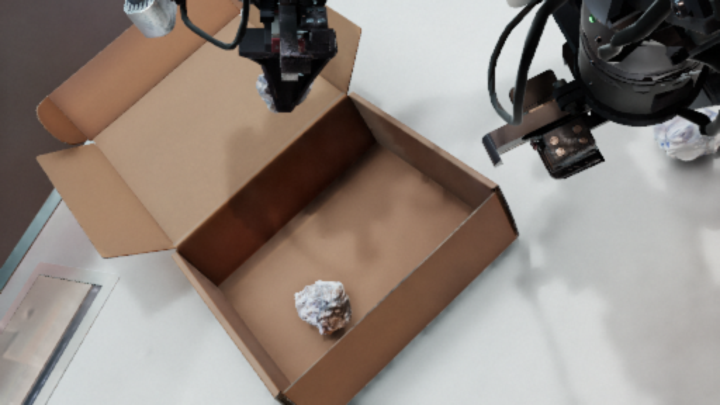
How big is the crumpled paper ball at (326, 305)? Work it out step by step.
Actual size ≈ 3.9 cm
Endpoints: (301, 318), (347, 295)
Size in the image = sqrt((347 - 301)^2 + (318 - 295)^2) = 51 px
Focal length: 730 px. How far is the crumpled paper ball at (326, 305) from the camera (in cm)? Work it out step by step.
Distance = focal length * actual size / size in the image = 730 * 3.9 / 51 = 55.8 cm
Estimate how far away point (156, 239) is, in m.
0.60
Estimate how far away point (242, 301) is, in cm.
61.2
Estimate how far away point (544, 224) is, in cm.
53.7
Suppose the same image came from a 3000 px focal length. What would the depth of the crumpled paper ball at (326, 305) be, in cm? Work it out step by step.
Distance = focal length * actual size / size in the image = 3000 * 3.9 / 51 = 229.4 cm
